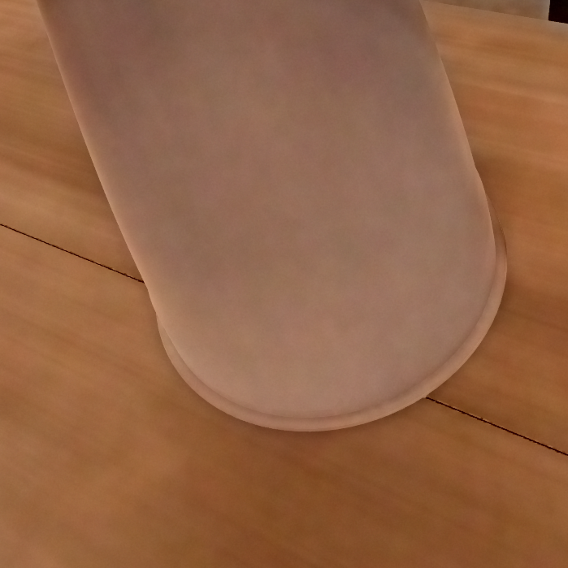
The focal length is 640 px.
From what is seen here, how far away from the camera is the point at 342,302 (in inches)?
5.24

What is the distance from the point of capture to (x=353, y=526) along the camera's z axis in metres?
0.149

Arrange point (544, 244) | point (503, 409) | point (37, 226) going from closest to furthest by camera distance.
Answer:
point (503, 409)
point (544, 244)
point (37, 226)

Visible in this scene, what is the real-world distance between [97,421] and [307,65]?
12.4 centimetres

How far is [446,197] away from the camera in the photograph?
13.5 cm

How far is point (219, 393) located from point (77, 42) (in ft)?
0.326

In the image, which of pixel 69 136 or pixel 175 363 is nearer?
pixel 175 363

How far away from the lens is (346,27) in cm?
10.1

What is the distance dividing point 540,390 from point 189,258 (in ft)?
0.304

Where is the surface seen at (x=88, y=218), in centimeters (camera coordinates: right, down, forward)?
(-6.7, -2.2, 22.8)

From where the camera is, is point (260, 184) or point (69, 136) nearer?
point (260, 184)

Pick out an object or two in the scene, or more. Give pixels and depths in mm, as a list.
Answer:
- translucent white cup (288, 153): 108 mm

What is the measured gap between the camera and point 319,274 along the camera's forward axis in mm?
126

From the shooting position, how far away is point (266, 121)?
10.4cm

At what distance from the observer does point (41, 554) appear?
167 mm

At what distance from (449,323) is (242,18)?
0.090 metres

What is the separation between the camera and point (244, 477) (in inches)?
6.41

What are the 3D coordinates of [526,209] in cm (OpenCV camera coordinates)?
(7.2, -2.2, 18.4)
